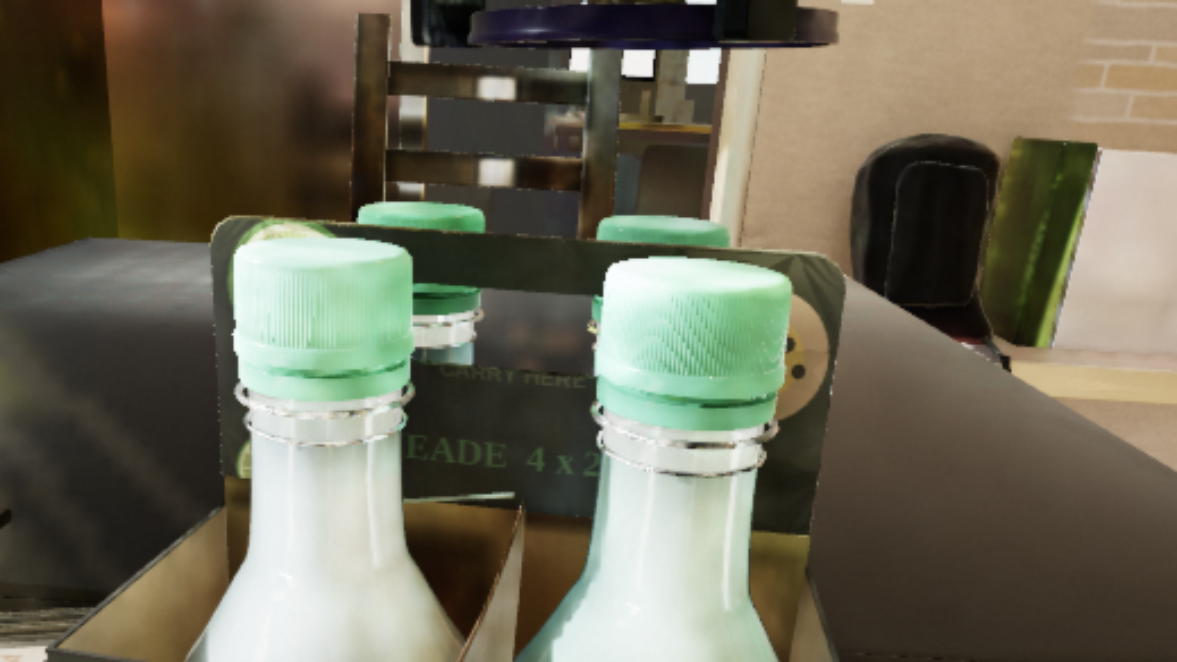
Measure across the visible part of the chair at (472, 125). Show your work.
Physical span: about 40.1 cm
Edges: (354, 117), (618, 136)
Span in pixels = sqrt((618 - 354)^2 + (136 - 117)^2) = 265 px
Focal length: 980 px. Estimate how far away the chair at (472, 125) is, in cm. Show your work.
Depth = focal length * physical span / span in pixels = 980 * 40.1 / 265 = 148.3 cm
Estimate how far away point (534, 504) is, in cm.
17.5
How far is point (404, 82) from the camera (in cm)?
148.5
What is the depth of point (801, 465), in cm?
16.5
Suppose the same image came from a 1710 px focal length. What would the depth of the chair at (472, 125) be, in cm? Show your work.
Depth = focal length * physical span / span in pixels = 1710 * 40.1 / 265 = 258.8 cm
